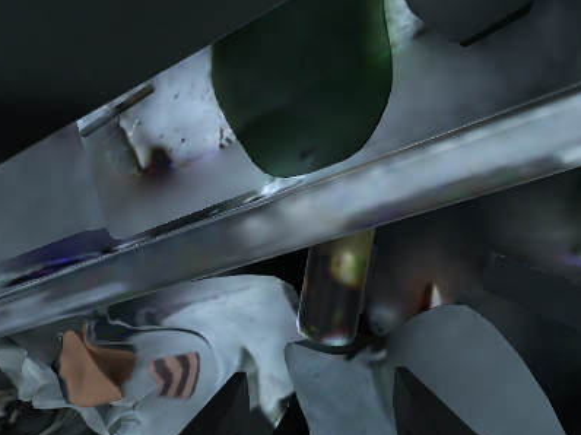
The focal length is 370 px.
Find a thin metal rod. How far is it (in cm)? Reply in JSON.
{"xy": [137, 95], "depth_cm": 24.1}
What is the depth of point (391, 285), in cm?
19.5
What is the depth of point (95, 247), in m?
0.246
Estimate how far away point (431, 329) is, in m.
0.134
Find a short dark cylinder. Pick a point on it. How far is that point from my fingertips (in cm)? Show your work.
Where the fingertips would meet: pixel (321, 386), depth ≈ 10.5 cm
Short dark cylinder: pixel (330, 292), depth ≈ 13.3 cm
Forward = object depth − fingertip depth = 13.3 − 10.5 = 2.8 cm
Right of the fingertips ≈ 0.3 cm
Down from the fingertips ≈ -2.1 cm
Total distance = √(forward² + right² + down²) = √(2.8² + 0.3² + (-2.1)²) = 3.5 cm
